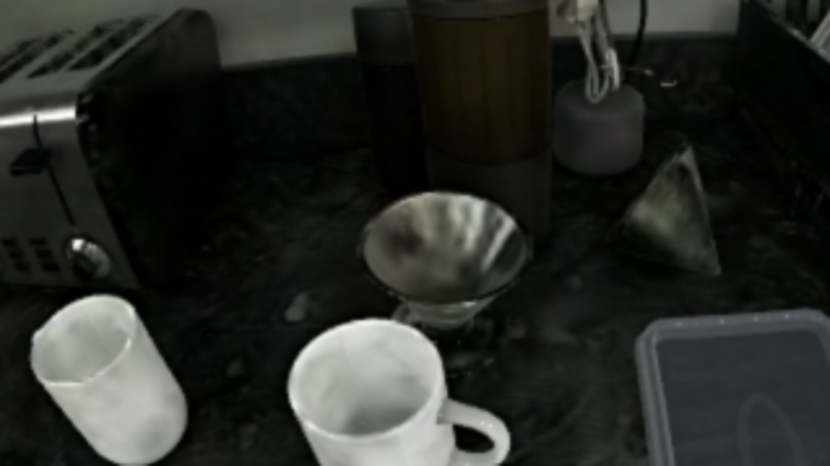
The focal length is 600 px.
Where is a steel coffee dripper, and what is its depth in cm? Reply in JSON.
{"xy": [425, 235], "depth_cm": 40.3}
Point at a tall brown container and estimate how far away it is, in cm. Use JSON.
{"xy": [456, 68], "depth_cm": 39.2}
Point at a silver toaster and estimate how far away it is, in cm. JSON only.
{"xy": [29, 152], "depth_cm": 36.8}
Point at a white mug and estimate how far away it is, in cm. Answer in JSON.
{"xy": [360, 430], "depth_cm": 33.4}
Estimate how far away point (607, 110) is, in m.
0.53
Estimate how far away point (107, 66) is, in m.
0.41
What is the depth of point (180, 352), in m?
0.40
